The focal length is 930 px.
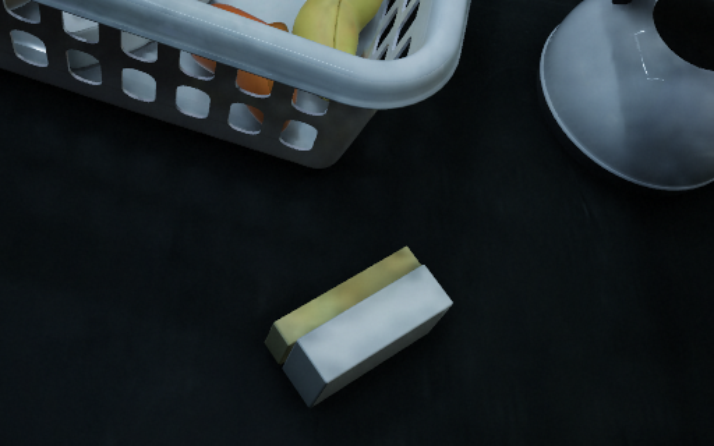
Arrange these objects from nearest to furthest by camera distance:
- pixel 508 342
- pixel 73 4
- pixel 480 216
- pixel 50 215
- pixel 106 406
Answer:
pixel 73 4 → pixel 106 406 → pixel 50 215 → pixel 508 342 → pixel 480 216

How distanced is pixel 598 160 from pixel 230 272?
20.6 cm

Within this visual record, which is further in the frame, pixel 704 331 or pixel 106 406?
pixel 704 331

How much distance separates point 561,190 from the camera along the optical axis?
1.636 feet

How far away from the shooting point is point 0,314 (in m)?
0.394

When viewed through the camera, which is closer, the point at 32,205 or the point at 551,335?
the point at 32,205

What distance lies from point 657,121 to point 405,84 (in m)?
0.171

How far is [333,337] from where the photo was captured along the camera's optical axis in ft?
1.267

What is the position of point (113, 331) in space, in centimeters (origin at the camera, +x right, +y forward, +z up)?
(-10.5, 40.2, -4.7)

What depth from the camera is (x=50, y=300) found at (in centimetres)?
40.2

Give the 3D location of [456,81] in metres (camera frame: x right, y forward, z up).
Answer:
(0.055, 0.516, 0.079)

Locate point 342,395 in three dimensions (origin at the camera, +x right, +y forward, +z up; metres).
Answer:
(-0.007, 0.414, -0.077)

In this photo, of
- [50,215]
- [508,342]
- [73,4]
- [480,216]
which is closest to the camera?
[73,4]

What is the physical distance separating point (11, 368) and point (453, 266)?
20.9 cm

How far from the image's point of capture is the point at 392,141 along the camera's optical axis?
486 mm

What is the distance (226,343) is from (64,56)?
0.146 meters

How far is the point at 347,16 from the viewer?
46.5cm

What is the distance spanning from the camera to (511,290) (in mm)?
461

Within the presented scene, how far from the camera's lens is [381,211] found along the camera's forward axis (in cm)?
46.4

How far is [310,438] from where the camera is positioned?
40.2cm

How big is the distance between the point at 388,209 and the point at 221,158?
8.7cm

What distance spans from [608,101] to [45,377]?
30.1 centimetres
